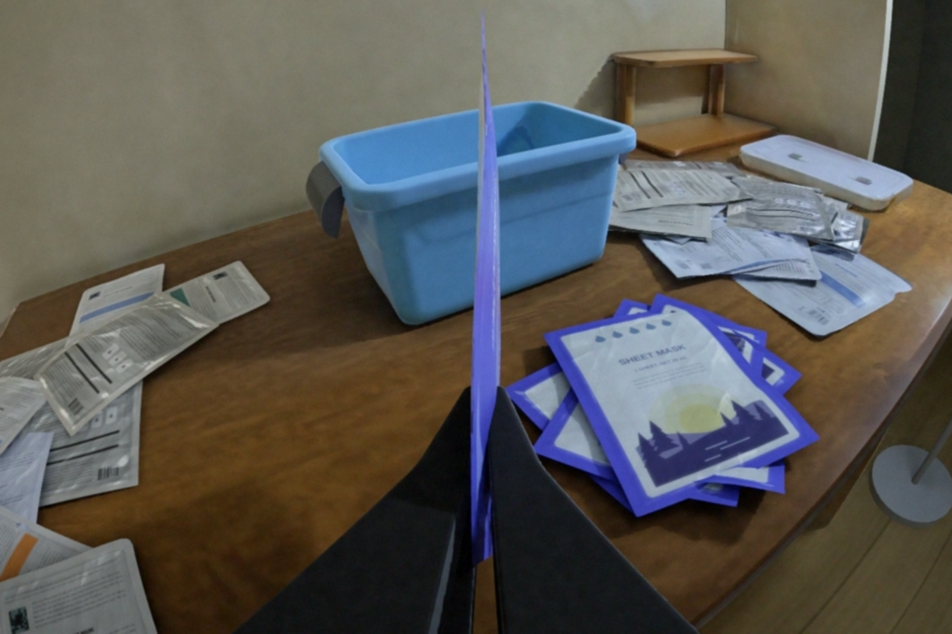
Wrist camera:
Operator: Tell me how to nudge the arm so it's aiming right at the silver grey packet at <84, 458>. (Unit: cm)
Robot: left: 29.8 and down: 16.9
Operator: If we only count the gripper's forward direction, how far is the silver grey packet at <84, 458> from the fingertips? (Unit: cm) Leave out the unit.
Robot: 7.9
Operator: How much more forward travel do the fingers need to be level with the silver packet at <130, 338>? (Unit: cm) Leave out the unit.
Robot: 20.4
Operator: Does the end effector have to travel left to line up with the silver packet at <130, 338>?
Robot: yes
